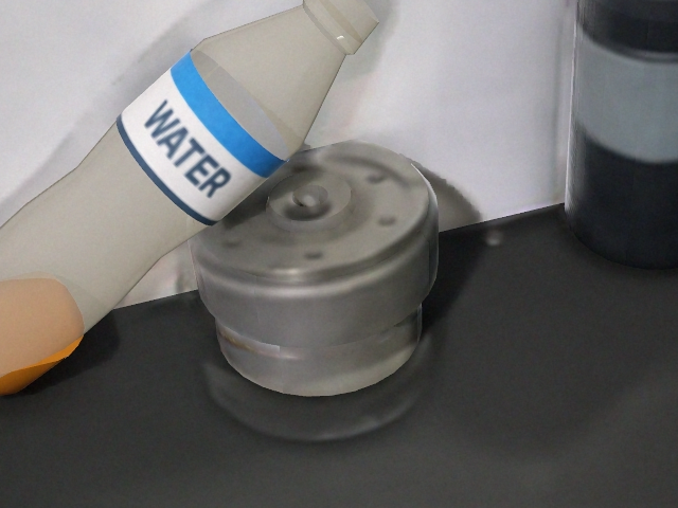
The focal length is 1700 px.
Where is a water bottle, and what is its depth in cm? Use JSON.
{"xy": [225, 126], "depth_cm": 69.6}
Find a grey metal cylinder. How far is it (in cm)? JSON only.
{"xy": [367, 213], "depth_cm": 74.9}
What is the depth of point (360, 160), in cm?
78.0
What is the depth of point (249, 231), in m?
0.74
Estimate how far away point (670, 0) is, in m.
0.70
